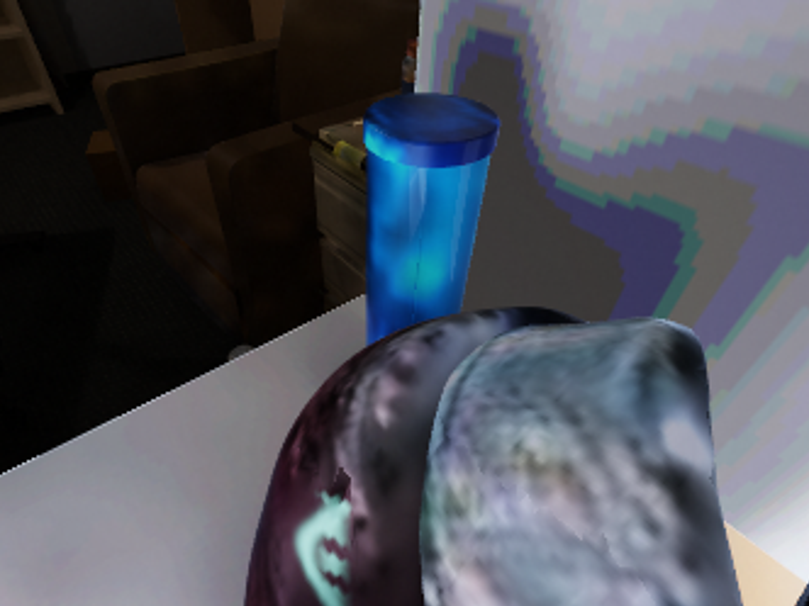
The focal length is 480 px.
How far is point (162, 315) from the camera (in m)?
1.621
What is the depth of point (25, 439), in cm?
127.3
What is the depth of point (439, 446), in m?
0.178
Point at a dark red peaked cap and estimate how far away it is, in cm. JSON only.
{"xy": [361, 602], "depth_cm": 17.4}
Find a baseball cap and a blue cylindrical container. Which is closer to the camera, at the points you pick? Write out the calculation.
Baseball cap: pixel (539, 480), depth ≈ 14.8 cm
Blue cylindrical container: pixel (439, 169), depth ≈ 24.8 cm
Comparison: 14.8 < 24.8
Answer: baseball cap
